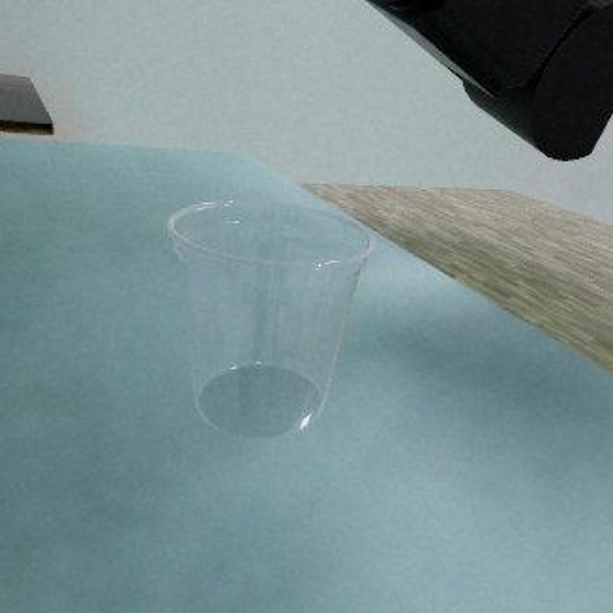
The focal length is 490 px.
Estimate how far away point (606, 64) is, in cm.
29.7
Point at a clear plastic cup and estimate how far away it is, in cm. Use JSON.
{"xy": [284, 270], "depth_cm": 14.5}
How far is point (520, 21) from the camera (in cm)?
25.7
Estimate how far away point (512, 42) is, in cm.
26.3
